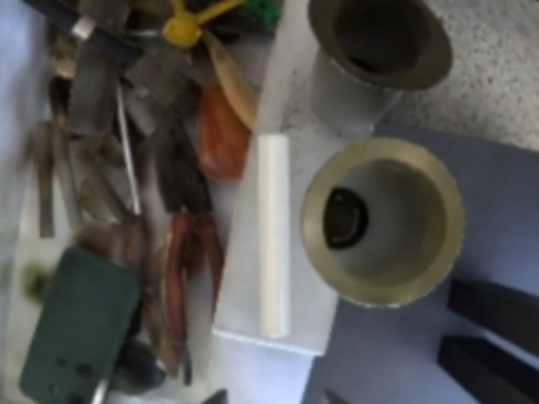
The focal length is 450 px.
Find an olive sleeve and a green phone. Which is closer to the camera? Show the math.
Olive sleeve: pixel (425, 197), depth: about 15.0 cm
Green phone: pixel (67, 354), depth: about 36.1 cm
Compare the depths: 15.0 < 36.1
Closer: olive sleeve
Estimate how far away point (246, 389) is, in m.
0.288
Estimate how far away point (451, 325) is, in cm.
67.3
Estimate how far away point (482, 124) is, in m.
0.922
